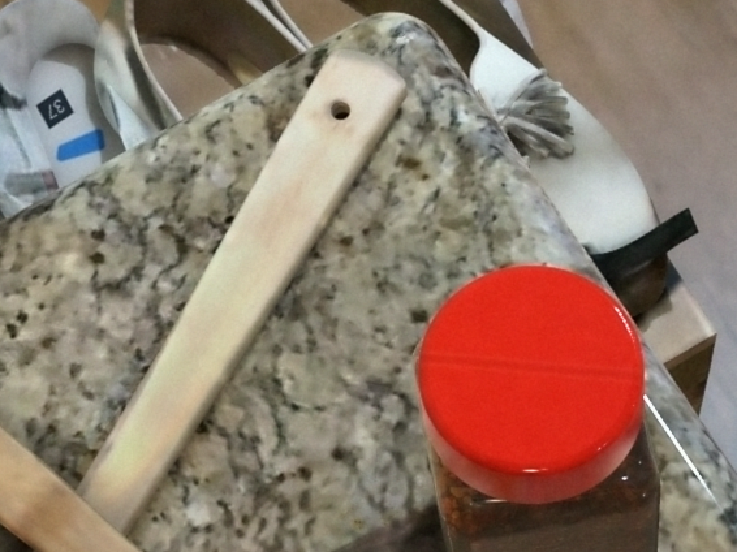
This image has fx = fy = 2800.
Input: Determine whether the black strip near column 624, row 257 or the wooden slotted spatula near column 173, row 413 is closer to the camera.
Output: the wooden slotted spatula
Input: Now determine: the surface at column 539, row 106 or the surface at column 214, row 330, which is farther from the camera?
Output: It's the surface at column 539, row 106.
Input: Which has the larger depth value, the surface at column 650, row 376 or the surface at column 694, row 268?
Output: The surface at column 694, row 268 is further.
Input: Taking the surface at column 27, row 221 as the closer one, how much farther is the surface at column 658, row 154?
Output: The surface at column 658, row 154 is 922 mm farther back.
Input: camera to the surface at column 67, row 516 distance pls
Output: I'd estimate 816 mm.
